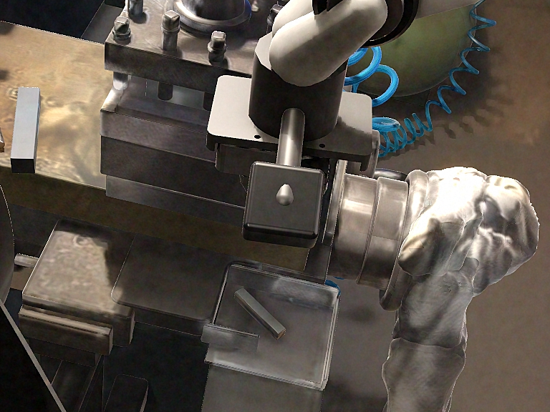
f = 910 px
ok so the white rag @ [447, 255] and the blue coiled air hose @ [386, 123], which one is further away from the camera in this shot blue coiled air hose
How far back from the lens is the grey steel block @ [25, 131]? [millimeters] 822
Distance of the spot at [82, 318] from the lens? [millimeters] 782
